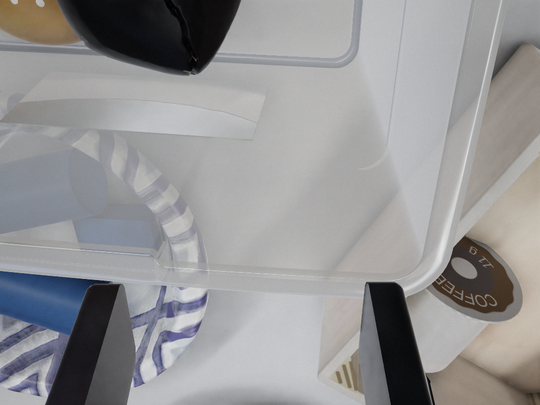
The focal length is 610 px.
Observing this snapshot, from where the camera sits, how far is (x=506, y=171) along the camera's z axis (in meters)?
0.177

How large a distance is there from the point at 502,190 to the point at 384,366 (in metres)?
0.105

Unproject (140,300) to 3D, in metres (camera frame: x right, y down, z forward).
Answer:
(-0.062, 0.047, 0.291)

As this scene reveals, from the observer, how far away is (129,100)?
20.9cm

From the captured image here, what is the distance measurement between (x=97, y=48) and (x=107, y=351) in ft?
0.365

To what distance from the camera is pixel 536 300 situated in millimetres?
265

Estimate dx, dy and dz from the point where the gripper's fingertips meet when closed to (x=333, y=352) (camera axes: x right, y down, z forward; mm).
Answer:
(27, 33, 104)

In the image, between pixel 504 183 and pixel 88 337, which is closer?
pixel 88 337

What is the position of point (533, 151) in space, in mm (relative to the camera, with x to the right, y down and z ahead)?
(75, -15, 173)

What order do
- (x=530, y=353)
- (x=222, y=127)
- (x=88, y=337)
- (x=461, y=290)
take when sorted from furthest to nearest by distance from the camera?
(x=530, y=353) → (x=461, y=290) → (x=222, y=127) → (x=88, y=337)

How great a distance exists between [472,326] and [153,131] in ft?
0.453

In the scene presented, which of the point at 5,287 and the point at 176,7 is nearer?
the point at 176,7

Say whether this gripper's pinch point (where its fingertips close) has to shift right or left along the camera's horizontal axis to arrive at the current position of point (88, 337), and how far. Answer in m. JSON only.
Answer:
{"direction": "left", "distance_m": 0.025}

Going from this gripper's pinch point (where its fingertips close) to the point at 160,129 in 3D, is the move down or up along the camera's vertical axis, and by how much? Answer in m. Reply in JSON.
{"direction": "up", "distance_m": 0.045}

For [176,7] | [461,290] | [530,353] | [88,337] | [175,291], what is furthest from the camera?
[530,353]

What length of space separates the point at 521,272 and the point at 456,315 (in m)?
0.053

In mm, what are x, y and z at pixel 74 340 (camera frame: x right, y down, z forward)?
(-32, 22, 98)

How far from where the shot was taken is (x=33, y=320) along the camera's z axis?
272mm

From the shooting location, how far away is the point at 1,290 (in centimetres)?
26.7

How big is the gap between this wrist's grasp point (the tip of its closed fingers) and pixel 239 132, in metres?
0.085

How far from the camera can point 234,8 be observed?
181mm

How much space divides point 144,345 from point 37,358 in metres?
0.058

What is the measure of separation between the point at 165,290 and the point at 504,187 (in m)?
0.155

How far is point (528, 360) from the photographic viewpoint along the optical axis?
0.281m

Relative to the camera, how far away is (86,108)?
204 mm

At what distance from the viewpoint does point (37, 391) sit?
0.287 m
